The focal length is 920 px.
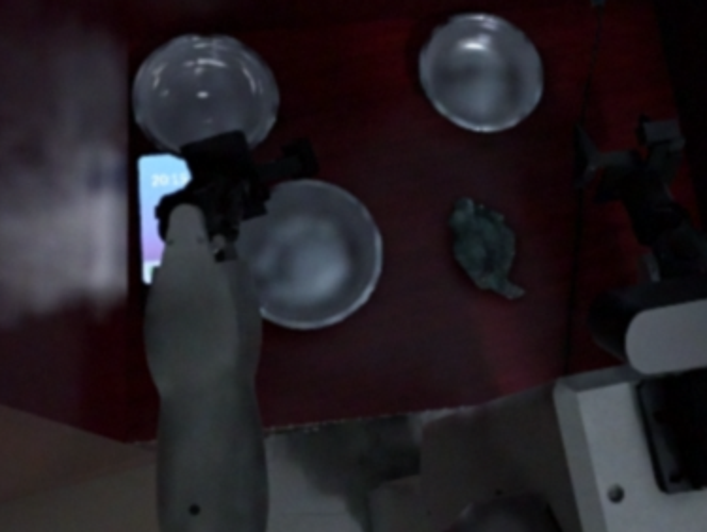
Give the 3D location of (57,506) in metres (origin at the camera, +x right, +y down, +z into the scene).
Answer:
(-0.537, 0.437, 1.839)

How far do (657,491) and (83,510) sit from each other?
153.5 cm

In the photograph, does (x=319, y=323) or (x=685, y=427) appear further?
(x=319, y=323)

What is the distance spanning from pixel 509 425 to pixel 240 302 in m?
0.382

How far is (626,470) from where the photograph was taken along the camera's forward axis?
0.492 m

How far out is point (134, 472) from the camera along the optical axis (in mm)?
1864

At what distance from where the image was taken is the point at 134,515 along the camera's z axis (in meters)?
1.848

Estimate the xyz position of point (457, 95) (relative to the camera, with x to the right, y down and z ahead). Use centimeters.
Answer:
(14.5, -24.0, 127.7)

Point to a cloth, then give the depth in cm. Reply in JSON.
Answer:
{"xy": [481, 231], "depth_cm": 122.2}

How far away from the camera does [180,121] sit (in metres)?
1.226

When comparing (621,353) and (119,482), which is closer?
(621,353)

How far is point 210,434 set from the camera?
0.900m

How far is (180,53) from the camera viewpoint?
121.3cm

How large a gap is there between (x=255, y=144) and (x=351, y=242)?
17.5 centimetres

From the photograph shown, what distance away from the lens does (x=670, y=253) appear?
996mm

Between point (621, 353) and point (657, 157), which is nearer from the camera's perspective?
point (621, 353)

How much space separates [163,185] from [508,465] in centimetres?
71.2

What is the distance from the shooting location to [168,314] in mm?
902
